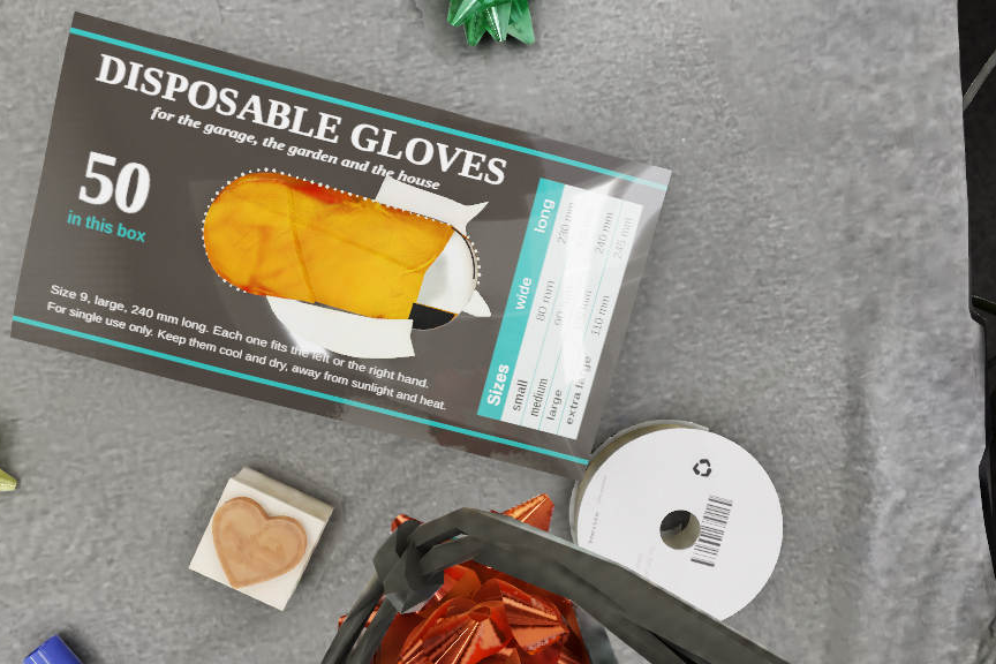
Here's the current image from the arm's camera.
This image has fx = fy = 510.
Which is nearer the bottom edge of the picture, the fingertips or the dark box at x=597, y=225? the fingertips
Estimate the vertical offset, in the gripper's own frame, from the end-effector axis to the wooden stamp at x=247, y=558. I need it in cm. 3.4 centimetres down
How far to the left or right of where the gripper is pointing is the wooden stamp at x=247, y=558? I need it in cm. 10.9 centimetres to the left
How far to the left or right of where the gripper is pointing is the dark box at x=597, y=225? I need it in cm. 4.8 centimetres to the right
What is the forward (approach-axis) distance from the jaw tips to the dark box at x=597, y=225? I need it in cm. 6.4 centimetres
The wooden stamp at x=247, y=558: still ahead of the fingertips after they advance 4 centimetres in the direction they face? yes
